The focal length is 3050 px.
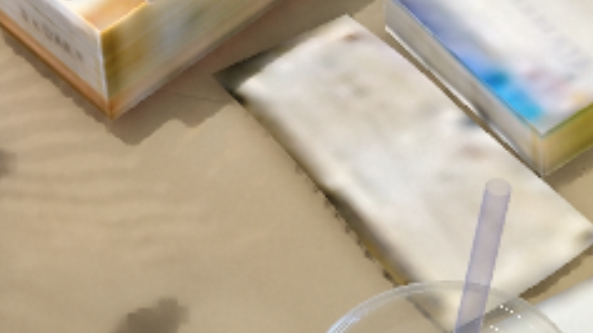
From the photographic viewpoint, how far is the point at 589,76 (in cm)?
115.8

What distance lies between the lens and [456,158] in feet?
3.812

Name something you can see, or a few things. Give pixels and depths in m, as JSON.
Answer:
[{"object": "flat white medicine box", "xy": [514, 53], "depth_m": 1.169}]

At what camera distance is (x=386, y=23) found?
1.208 metres

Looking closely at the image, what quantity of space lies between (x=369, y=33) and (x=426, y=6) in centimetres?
3.2

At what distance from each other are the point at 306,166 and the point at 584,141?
0.106 meters

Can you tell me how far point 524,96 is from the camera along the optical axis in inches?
45.40

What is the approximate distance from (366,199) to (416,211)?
20 mm

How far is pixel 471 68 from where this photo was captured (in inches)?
45.80

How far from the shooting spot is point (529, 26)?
3.868ft

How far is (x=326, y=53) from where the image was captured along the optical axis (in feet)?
3.936

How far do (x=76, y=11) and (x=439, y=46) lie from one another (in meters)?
0.140

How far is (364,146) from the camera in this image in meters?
1.168

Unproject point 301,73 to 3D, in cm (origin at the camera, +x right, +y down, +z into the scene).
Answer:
(0.2, -3.6, 119.4)

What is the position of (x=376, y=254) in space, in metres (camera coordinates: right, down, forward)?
(0.030, 0.033, 1.136)
